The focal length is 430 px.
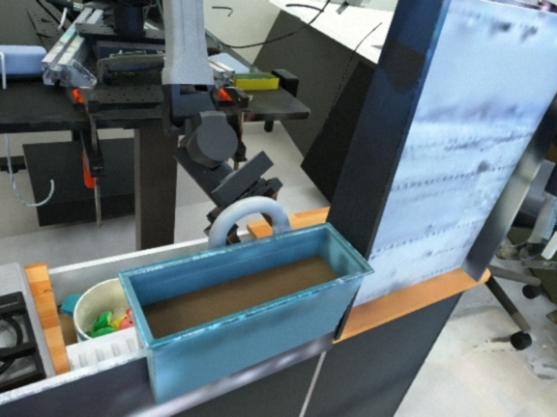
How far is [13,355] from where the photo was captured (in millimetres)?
498

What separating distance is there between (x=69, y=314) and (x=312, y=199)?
1.486 metres

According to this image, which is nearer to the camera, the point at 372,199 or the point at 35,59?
the point at 372,199

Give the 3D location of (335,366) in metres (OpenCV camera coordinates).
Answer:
(0.096, 0.266, 0.721)

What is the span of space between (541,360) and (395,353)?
934 mm

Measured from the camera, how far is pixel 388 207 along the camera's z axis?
56.8cm

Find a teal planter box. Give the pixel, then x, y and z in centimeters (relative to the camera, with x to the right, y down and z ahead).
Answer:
(291, 301), at (1.4, 9.5, 44.1)

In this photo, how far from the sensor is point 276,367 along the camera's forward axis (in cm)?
59.2

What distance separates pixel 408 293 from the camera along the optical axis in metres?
0.732

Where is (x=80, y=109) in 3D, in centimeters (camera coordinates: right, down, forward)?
(-32.9, -16.6, 75.4)

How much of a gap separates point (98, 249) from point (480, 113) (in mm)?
1345

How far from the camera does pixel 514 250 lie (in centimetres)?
118.6

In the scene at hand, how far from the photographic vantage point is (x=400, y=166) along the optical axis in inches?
20.82

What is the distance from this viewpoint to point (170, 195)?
99.1cm

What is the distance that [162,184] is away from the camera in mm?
965

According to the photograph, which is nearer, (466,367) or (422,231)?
(422,231)

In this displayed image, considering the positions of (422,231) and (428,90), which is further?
(422,231)

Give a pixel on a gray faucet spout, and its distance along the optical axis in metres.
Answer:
(239,210), 0.486 metres

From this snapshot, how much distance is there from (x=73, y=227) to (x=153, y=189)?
0.797 metres
